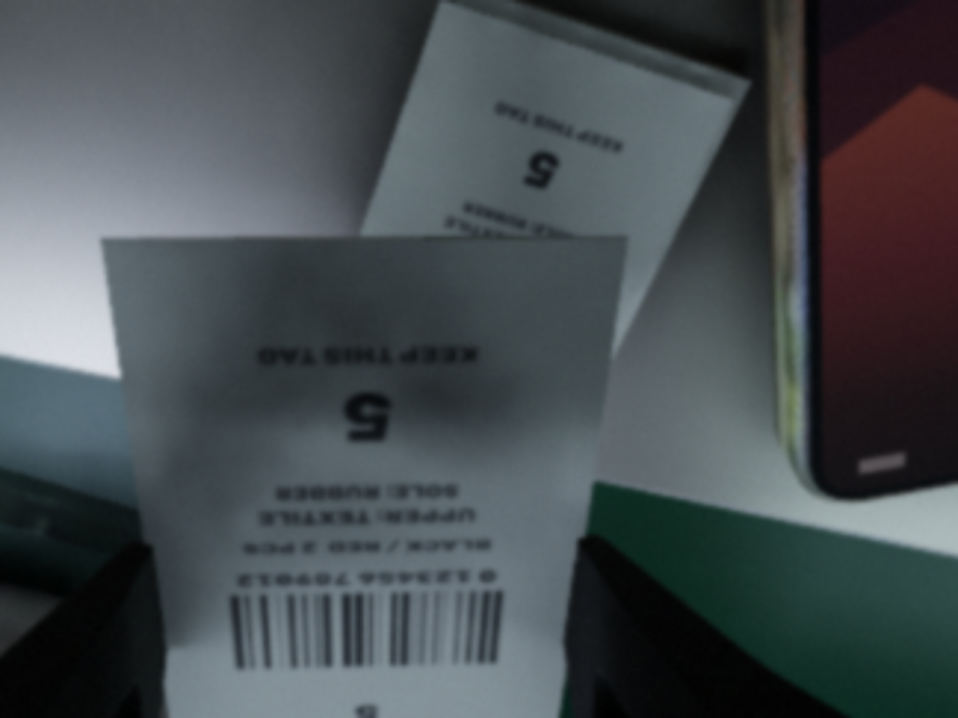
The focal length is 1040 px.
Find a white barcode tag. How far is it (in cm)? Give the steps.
Location: (359, 533)
Endpoints: (142, 528), (585, 528)
Apparent size = 585 − 142 = 443 px
True size ≈ 4.6 cm
Depth = focal length × true size / apparent size = 1040 × 4.6 / 443 = 10.8 cm
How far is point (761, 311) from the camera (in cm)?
18.1
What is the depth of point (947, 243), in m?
0.159
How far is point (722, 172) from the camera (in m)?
0.168
